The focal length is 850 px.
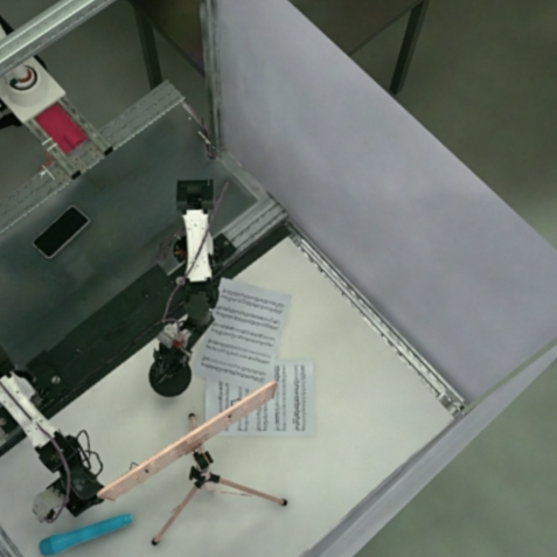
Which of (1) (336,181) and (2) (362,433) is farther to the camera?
(2) (362,433)

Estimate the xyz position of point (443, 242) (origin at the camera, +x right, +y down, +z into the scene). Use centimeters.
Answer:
(35.9, -7.9, 184.9)

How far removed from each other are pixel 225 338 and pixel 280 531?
0.546 m

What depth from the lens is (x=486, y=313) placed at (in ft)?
6.280

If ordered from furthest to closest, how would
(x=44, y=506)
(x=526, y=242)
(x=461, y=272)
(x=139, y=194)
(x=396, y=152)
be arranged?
(x=139, y=194), (x=44, y=506), (x=461, y=272), (x=396, y=152), (x=526, y=242)

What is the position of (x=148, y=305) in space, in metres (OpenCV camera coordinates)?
(-0.370, 0.077, 2.427)

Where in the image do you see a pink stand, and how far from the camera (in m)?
[209,432], 1.770 m

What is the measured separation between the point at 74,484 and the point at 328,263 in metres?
0.997

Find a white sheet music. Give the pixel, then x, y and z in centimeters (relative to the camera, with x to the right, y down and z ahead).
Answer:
(249,360), at (-8.2, 22.9, 237.8)

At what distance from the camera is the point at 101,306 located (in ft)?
7.932

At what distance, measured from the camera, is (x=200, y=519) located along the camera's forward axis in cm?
223.5

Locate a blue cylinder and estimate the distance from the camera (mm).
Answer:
(57, 547), 2154 mm

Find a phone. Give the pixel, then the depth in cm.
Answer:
(56, 230), 247.8 cm

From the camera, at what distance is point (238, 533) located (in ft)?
7.305

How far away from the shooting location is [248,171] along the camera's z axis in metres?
2.576

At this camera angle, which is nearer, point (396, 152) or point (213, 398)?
point (396, 152)

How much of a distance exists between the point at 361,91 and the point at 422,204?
0.928 ft

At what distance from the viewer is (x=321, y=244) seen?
248.9 centimetres

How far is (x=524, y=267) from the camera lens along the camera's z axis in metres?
1.642

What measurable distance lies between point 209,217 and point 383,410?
75.6 cm

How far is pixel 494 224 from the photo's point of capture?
1.625 metres
